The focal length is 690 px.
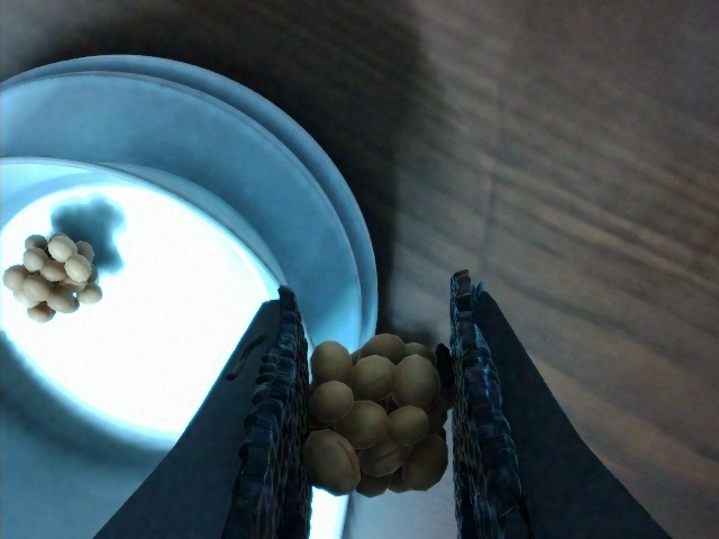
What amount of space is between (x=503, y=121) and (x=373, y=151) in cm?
4.3

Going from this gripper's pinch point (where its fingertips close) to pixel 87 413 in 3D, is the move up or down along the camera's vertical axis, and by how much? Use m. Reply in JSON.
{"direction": "down", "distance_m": 0.036}

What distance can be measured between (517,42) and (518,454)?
176 millimetres

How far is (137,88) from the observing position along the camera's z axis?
0.181 m

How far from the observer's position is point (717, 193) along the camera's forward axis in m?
0.231

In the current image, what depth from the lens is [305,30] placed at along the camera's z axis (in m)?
0.213

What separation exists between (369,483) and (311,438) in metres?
0.013

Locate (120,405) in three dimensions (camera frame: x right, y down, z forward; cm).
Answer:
(-7.3, 4.2, 21.0)

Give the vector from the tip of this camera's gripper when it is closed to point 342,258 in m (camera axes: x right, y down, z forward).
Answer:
(-0.008, -0.012, 0.093)

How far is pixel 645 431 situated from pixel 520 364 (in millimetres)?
212

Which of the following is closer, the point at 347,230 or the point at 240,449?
the point at 240,449

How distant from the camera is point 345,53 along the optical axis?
215 mm

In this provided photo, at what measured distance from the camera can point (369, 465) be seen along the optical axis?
3.61 inches

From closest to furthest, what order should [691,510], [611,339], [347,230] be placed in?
[347,230], [611,339], [691,510]

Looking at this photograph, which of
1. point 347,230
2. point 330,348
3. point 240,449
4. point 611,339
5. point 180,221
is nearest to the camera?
point 240,449

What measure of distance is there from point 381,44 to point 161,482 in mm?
177

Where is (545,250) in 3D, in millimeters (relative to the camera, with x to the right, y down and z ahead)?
(64, -6, 238)

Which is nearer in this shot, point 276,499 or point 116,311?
point 276,499

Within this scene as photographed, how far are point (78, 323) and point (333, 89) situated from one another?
10.6 cm

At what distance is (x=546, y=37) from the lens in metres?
0.213

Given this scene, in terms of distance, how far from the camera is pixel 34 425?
211mm

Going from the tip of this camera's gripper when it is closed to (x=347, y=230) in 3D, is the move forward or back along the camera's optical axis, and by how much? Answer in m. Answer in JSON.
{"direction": "forward", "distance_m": 0.106}

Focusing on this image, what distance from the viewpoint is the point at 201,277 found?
0.195 metres

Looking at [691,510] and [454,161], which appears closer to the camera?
[454,161]

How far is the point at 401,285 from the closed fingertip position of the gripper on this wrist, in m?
0.139

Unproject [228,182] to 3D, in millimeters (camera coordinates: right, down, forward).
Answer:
(-36, -24, 189)

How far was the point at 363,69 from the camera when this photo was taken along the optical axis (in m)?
0.216
